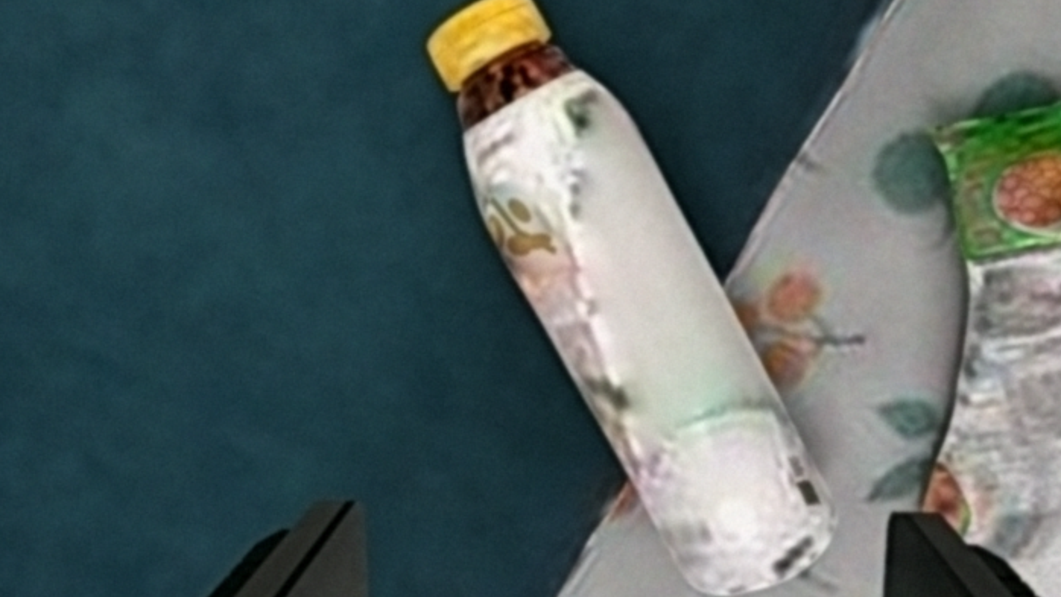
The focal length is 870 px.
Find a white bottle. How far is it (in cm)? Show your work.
Position in the image: (754, 488)
Edge pixels: (498, 56), (775, 583)
Size in pixels = √((775 - 498)² + (583 - 56)²) = 595 px
Actual size ≈ 19.5 cm
Distance from the camera = focal length · actual size / size in pixels = 870 · 19.5 / 595 = 28.5 cm
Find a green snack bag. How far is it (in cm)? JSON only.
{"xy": [1055, 313], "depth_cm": 30.5}
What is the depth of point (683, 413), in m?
0.281
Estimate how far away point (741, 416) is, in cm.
28.5
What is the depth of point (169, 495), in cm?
36.5
